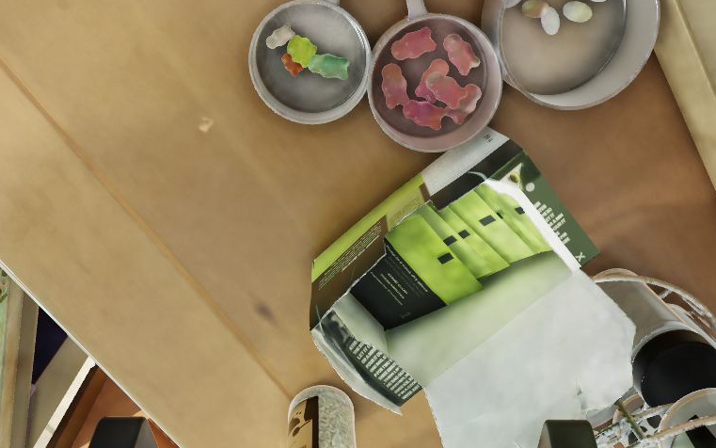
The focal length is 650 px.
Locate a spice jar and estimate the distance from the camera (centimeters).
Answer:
(322,417), 40.2 centimeters

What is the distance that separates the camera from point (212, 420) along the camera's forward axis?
44.0 centimetres

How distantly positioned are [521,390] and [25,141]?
292 millimetres

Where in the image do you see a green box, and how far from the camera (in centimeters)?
(576, 329), 29.6 centimeters

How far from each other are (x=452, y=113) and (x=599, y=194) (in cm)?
11.2

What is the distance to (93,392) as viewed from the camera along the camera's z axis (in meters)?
0.684

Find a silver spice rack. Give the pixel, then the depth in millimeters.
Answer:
[603,417], 451 millimeters

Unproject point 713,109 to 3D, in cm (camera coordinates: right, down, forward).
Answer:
(19.1, -6.1, 34.3)

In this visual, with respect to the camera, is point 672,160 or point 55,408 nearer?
point 672,160

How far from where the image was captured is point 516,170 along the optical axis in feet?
1.004

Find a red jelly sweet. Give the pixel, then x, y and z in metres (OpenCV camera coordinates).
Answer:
[423, 116], at (0.037, -0.060, 0.362)

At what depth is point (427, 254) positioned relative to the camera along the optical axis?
1.210ft

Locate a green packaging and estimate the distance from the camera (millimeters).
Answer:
(501,215), 346 millimeters

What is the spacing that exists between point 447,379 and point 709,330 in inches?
8.79

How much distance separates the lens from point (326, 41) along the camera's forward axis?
0.355m

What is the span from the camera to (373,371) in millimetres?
330

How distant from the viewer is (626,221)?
1.330 ft

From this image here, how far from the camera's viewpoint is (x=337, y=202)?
390 mm

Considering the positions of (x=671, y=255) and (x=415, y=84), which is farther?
(x=671, y=255)

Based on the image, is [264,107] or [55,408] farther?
[55,408]

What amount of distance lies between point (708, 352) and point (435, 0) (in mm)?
230

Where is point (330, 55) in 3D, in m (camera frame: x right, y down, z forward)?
(-0.014, -0.090, 0.350)
